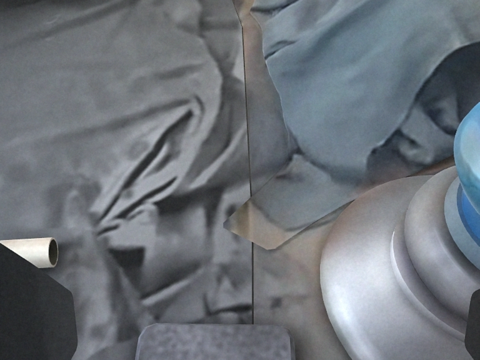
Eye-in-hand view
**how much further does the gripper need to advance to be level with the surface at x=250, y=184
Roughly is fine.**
Approx. 16 cm.

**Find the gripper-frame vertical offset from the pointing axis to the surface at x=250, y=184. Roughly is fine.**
Down by 2 cm.

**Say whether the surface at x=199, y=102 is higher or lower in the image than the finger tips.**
Higher.

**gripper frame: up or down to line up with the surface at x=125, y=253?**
Down.

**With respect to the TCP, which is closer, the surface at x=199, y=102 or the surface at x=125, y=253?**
The surface at x=125, y=253.

